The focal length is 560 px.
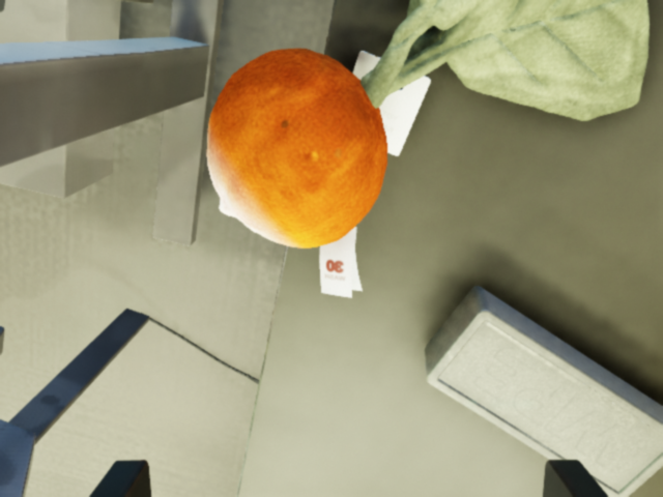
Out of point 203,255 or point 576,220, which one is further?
point 203,255

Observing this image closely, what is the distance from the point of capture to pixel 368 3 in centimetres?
24.7

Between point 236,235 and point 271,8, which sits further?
point 236,235

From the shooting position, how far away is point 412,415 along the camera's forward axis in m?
0.324

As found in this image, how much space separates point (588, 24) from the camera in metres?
0.218

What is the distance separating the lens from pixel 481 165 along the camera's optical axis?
267mm

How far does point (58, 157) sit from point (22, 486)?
2.055 ft

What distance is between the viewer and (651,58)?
24.1 cm

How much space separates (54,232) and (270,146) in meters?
1.090

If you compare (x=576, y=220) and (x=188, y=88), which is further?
(x=188, y=88)

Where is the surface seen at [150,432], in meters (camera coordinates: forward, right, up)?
(1.311, -0.423, -0.431)

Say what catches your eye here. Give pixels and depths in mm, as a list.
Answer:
- grey long block (502, 374): 273 mm

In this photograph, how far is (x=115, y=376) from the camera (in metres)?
1.264

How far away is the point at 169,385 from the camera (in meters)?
1.254

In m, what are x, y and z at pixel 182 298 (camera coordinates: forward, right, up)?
(1.167, -0.310, -0.105)

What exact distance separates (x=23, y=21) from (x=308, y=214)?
701 millimetres

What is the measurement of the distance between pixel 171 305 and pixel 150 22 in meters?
0.553

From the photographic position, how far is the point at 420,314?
0.300m
